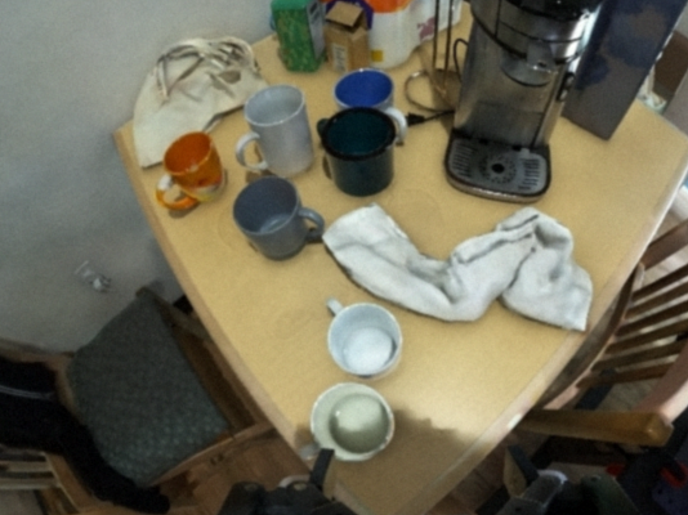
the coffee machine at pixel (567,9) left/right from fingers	14.7 cm to the right
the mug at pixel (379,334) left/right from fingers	3.7 cm to the left
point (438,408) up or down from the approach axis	down
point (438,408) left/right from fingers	3.4 cm to the right
